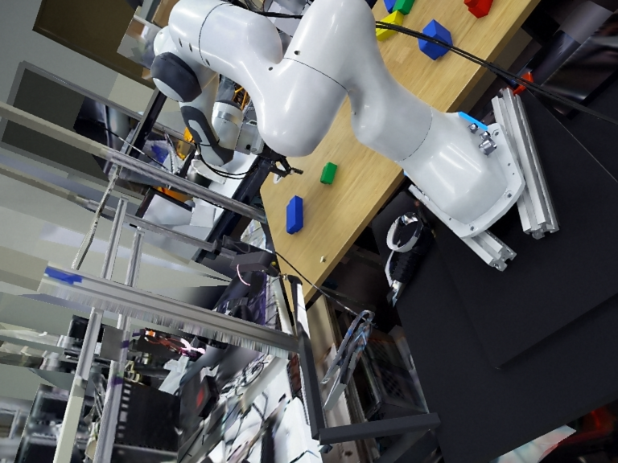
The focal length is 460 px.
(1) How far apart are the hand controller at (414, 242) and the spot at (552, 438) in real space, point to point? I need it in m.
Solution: around 0.92 metres
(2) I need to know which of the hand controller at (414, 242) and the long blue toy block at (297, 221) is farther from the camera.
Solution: the long blue toy block
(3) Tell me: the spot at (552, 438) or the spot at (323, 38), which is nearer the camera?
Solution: the spot at (323, 38)
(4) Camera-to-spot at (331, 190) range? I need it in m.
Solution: around 1.46 metres
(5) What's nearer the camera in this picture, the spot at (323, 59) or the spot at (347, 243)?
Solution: the spot at (323, 59)
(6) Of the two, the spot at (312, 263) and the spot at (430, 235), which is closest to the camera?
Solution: the spot at (430, 235)
